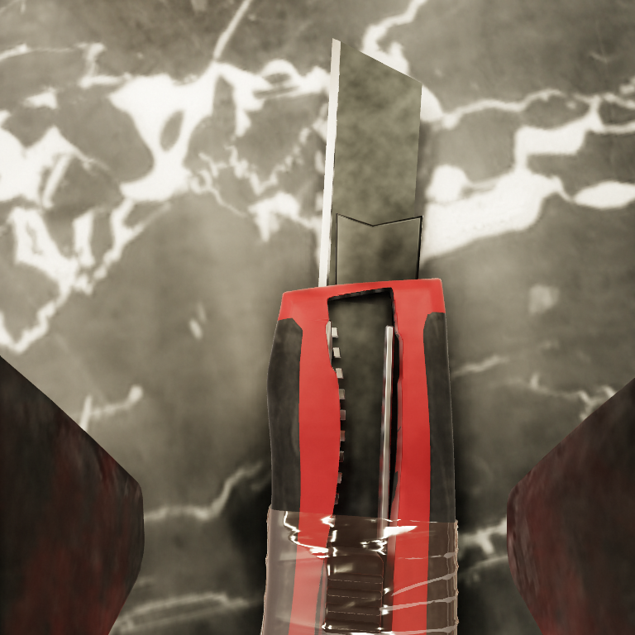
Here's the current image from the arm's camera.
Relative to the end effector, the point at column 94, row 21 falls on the left.
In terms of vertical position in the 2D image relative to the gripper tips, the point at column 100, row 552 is further down.
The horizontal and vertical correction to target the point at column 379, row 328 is 10 millimetres right and 16 millimetres up.
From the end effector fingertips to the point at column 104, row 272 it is 67 millimetres.
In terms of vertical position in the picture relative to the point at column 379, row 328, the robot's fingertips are further down.
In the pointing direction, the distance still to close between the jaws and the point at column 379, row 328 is 25 millimetres.
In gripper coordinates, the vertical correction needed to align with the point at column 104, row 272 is 24 millimetres up.
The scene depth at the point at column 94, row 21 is 137 millimetres.
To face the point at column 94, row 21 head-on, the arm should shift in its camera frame up.
